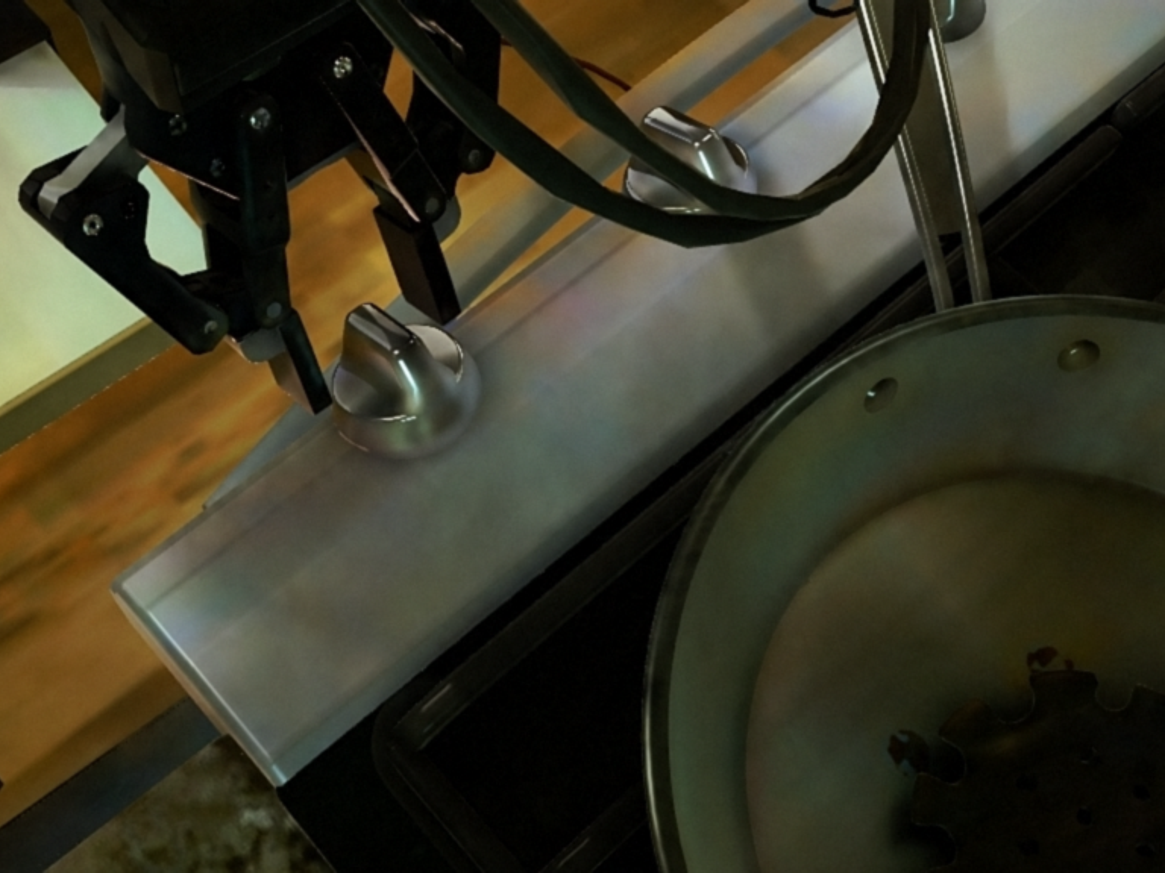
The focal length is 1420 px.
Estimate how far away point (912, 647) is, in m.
0.41
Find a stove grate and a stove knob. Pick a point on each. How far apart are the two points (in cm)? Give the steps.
Stove grate: at (413, 734), depth ≈ 40.7 cm
Stove knob: at (422, 408), depth ≈ 43.7 cm
Difference in the image plane ≈ 9.4 cm
Depth difference = 43.7 - 40.7 = 3.0 cm
Straight-line distance = √(difference in the image plane² + depth difference²) = √(9.4² + 3.0²) = 9.9 cm
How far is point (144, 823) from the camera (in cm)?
40.7
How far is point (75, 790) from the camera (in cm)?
121.7
